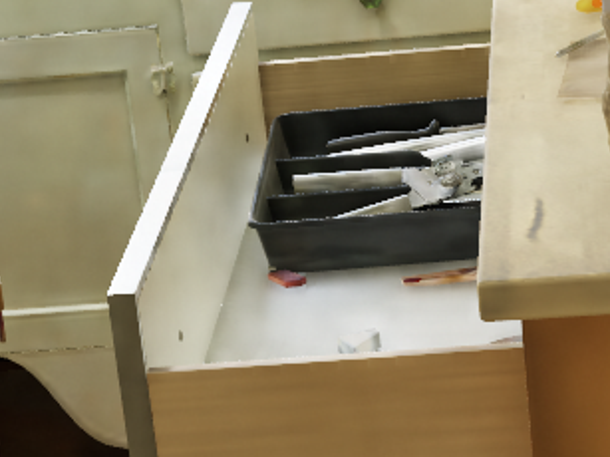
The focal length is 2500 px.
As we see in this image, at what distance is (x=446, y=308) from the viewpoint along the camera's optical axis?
2071 millimetres

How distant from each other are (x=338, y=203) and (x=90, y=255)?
0.948 meters

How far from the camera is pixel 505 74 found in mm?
2023

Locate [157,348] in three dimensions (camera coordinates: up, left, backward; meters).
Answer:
(-0.087, 0.107, -1.817)

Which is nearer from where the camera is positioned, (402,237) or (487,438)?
(487,438)

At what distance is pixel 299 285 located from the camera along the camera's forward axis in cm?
215.0

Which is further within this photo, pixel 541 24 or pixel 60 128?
pixel 60 128

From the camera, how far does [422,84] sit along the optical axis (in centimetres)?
248.2

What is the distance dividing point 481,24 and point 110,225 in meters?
0.536

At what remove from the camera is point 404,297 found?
2.107m

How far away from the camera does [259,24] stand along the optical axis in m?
3.021

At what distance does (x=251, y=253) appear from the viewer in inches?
88.56

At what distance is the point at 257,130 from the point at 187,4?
603 mm

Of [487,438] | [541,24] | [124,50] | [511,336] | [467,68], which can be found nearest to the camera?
[487,438]

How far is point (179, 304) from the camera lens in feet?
6.315

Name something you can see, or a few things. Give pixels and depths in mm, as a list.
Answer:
- can opener (436, 183): 2249 mm

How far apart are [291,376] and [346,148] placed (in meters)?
0.701

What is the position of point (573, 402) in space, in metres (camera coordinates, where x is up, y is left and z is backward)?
(-0.115, -0.177, -1.650)
